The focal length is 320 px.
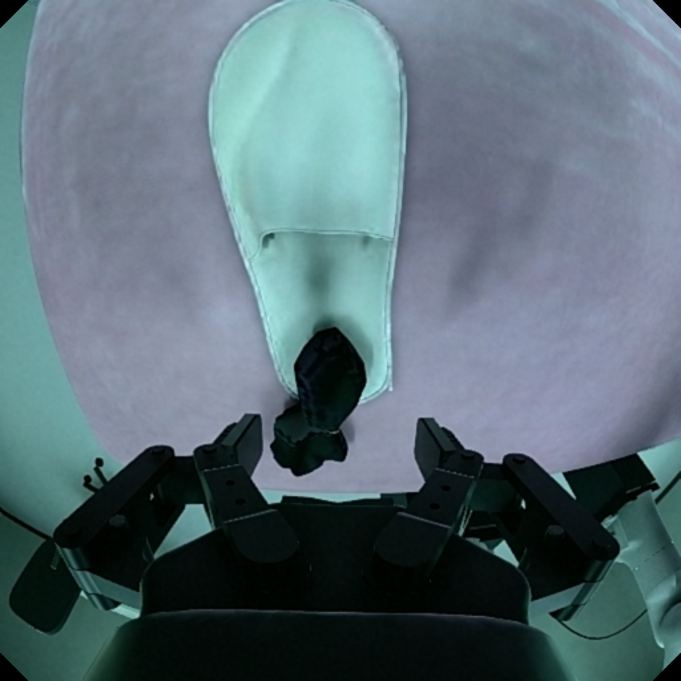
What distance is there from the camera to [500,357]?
0.754 ft

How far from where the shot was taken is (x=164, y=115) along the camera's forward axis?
138mm

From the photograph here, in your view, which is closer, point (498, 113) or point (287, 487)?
point (498, 113)

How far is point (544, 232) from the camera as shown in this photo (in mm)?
180

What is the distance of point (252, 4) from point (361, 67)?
8.4 cm

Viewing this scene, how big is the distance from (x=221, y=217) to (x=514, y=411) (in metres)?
0.29

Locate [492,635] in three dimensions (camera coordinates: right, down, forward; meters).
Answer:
(0.015, 0.029, 0.019)

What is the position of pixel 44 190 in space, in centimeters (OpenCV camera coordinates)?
(-22.7, -11.5, 14.8)

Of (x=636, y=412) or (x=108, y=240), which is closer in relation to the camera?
(x=108, y=240)

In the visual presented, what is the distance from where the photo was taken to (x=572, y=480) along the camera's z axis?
0.59 meters

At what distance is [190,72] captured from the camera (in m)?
0.13

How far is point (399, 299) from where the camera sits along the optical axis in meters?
0.20

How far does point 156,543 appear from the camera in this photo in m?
0.07

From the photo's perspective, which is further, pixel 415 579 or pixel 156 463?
pixel 156 463

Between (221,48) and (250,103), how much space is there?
0.06 metres

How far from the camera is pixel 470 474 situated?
0.09 meters

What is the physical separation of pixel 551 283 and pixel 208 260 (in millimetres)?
243

